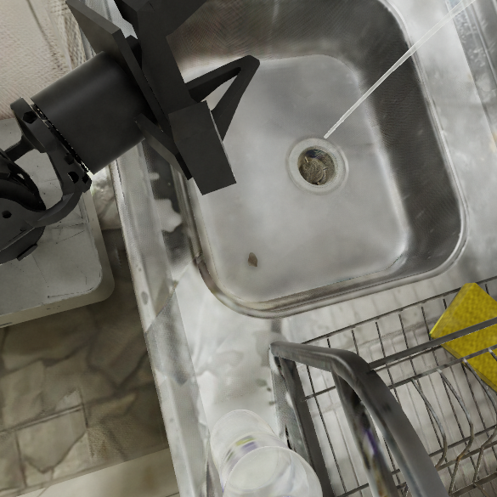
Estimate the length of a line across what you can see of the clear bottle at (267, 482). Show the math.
Actual size ≈ 5.8 cm
Edges: (222, 492), (315, 472)
Size in the image = √((315 - 222)² + (492 - 472)²) = 95 px
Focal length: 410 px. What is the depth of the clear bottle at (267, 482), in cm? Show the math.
Depth = focal length · actual size / size in the image = 410 · 5.8 / 95 = 25.0 cm
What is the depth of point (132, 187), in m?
0.443
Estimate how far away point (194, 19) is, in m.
0.538
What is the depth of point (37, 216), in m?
0.243
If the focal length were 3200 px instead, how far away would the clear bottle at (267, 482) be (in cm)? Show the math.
Depth = focal length · actual size / size in the image = 3200 · 5.8 / 95 = 195.4 cm
